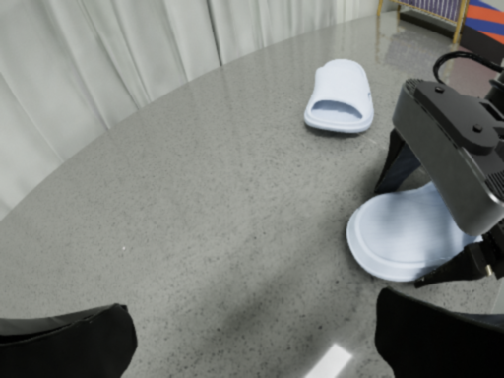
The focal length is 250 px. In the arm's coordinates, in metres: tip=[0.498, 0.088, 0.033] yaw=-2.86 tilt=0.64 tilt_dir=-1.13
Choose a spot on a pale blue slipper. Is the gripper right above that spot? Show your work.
Pale blue slipper: at (342, 95)
Spot straight below the gripper: (272, 341)
Error right in the image ~ 0.112 m
Error up in the image ~ 0.278 m
Image right, in the arm's axes = (cos(yaw), sin(yaw)) = (cos(-2.86), sin(-2.86)) = (-0.961, -0.278)
Image up, in the arm's axes = (-sin(yaw), cos(yaw)) = (0.278, -0.961)
Move = error right * image right + error up * image up = 0.112 * (-0.961, -0.278) + 0.278 * (0.278, -0.961) = (-0.030, -0.298) m
Goal = tip + move = (0.498, 0.088) + (-0.030, -0.298) = (0.468, -0.210) m
Distance to move = sqrt((-0.030)**2 + (-0.298)**2) = 0.300 m
Lined up (within 0.02 m)? 0.300 >= 0.02, so no
